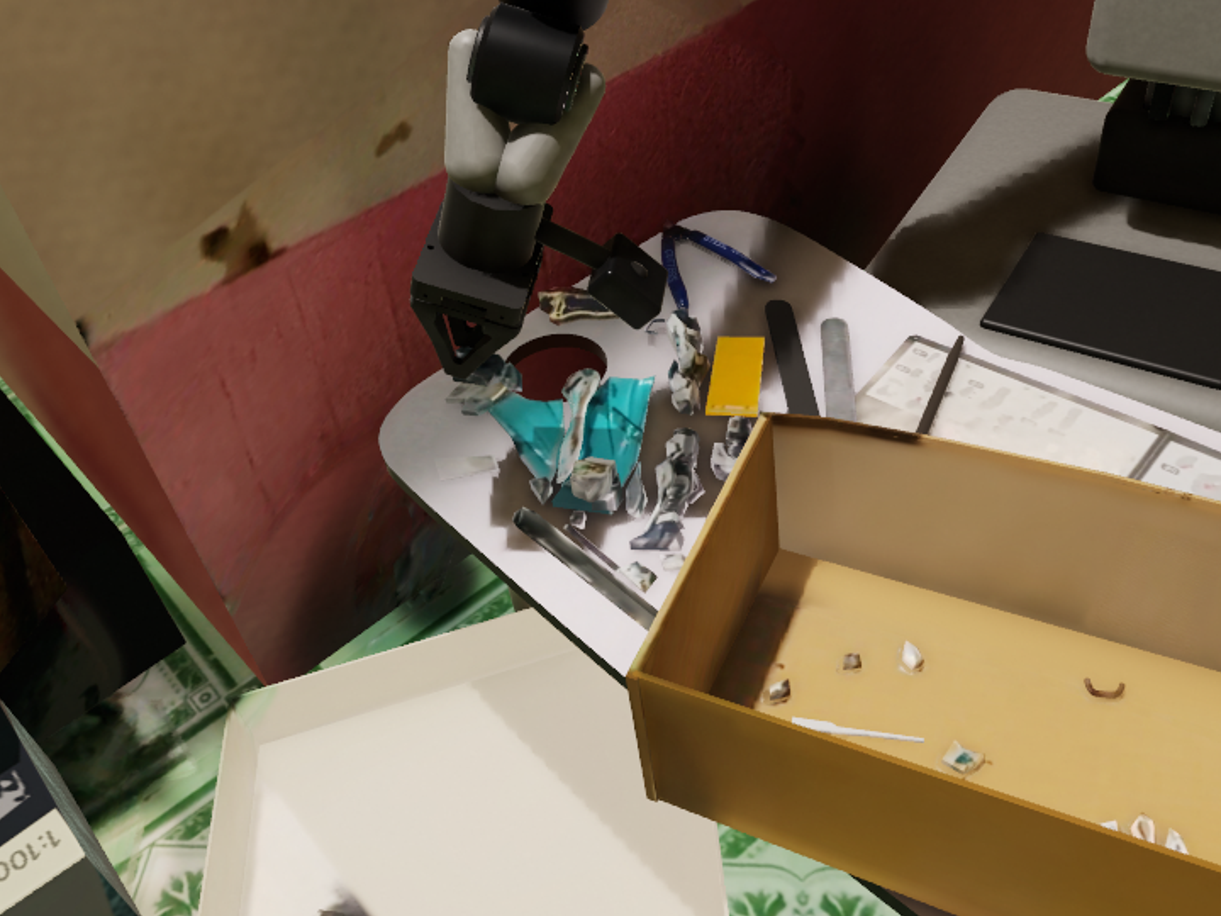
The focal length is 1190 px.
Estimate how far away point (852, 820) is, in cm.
57.2
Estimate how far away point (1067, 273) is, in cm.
108.1
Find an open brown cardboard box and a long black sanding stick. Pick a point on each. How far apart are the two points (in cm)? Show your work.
Open brown cardboard box: at (1064, 545), depth ≈ 65.2 cm
Long black sanding stick: at (780, 314), depth ≈ 92.0 cm
Gap in the image plane ≈ 19.0 cm
Depth gap = 92.0 - 65.2 = 26.8 cm
Distance = √(gap in the image plane² + depth gap²) = √(19.0² + 26.8²) = 32.9 cm
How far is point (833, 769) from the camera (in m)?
0.55
